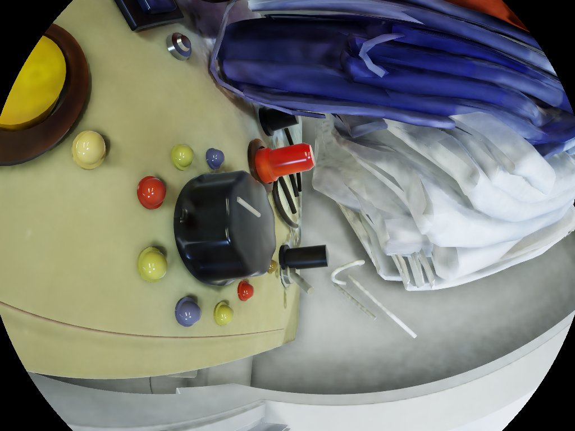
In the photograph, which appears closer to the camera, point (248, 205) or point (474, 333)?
point (248, 205)

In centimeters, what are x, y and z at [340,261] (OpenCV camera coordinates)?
(3.0, 2.6, 11.5)

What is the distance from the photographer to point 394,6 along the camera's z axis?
0.023 m

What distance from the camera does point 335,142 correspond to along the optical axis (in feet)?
0.285

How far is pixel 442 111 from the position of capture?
0.139ft

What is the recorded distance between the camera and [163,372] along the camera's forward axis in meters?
0.025

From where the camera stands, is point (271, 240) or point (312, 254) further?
point (312, 254)

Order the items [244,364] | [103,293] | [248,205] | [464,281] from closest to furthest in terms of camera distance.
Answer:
[103,293] → [248,205] → [464,281] → [244,364]

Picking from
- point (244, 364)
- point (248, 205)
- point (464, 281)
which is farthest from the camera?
point (244, 364)

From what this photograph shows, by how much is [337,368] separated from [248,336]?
0.195 feet

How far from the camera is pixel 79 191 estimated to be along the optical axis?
0.060ft

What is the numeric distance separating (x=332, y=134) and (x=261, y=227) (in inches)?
2.57

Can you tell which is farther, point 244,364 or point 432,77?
point 244,364

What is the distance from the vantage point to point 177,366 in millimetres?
28

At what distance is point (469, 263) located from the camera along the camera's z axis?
0.168ft

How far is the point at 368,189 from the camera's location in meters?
0.086

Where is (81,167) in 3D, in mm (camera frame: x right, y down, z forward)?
(-28, -7, 18)

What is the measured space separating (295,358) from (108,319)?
0.097 m

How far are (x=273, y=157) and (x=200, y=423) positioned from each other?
0.271 feet

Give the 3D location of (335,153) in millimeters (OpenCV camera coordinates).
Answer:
(28, -36, 116)

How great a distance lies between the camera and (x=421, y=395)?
1.49 inches

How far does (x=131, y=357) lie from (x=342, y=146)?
93 mm

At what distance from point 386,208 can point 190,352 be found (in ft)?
0.260
